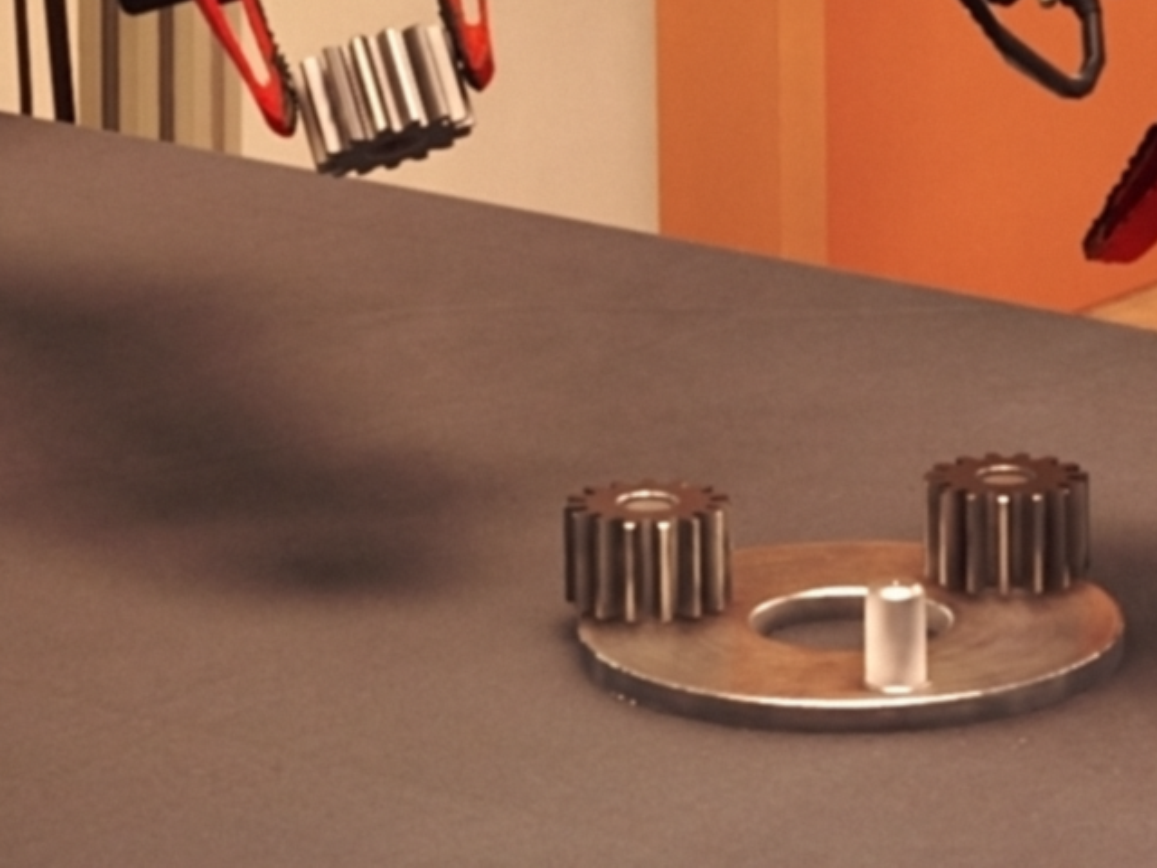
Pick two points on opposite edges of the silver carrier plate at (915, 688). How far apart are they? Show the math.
Physical span ≈ 13.6 cm
Opposite edges: (578, 637), (1122, 637)
Span in pixels = 1122 - 578 = 544 px
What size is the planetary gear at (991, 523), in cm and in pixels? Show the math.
Physical span ≈ 4.2 cm
Opposite edges: (923, 523), (1088, 523)
Span in pixels = 1088 - 923 = 165 px
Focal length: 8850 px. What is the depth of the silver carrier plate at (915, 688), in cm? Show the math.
Distance from the camera = focal length * physical span / span in pixels = 8850 * 13.6 / 544 = 221.2 cm
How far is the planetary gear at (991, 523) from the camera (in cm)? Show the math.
Distance from the camera = focal length * physical span / span in pixels = 8850 * 4.2 / 165 = 225.3 cm
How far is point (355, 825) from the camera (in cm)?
209.8
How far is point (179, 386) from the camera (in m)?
2.475
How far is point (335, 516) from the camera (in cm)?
234.8
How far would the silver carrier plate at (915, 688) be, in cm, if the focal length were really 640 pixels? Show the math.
Distance from the camera = focal length * physical span / span in pixels = 640 * 13.6 / 544 = 16.0 cm
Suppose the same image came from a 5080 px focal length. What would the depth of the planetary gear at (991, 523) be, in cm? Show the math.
Distance from the camera = focal length * physical span / span in pixels = 5080 * 4.2 / 165 = 129.3 cm
